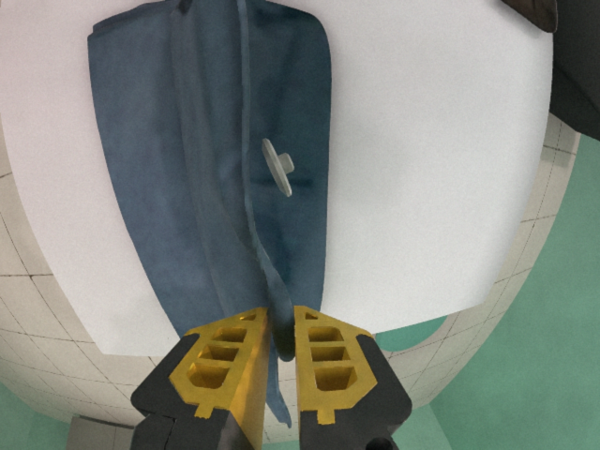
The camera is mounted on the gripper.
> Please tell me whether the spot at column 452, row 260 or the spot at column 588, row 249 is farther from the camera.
the spot at column 588, row 249
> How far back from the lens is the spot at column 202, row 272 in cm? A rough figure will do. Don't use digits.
eighteen centimetres
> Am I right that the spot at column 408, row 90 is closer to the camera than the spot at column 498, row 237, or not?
yes
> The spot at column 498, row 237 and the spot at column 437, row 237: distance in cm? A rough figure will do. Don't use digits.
fourteen centimetres
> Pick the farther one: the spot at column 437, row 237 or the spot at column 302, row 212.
the spot at column 437, row 237
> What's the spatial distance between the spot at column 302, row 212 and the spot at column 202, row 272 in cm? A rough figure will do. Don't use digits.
nine centimetres
